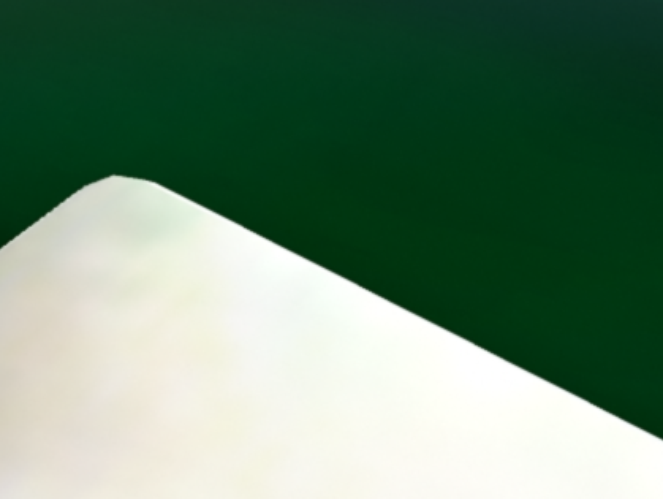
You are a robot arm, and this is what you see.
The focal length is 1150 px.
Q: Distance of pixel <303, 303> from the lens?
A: 21.5 cm.
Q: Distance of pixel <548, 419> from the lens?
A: 19.5 cm.
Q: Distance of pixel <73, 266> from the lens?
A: 22.4 cm.
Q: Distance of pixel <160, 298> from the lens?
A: 21.7 cm.
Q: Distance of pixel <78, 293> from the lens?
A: 21.9 cm.
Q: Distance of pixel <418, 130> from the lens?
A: 30.9 cm.
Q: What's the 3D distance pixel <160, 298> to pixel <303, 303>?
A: 2.7 cm.
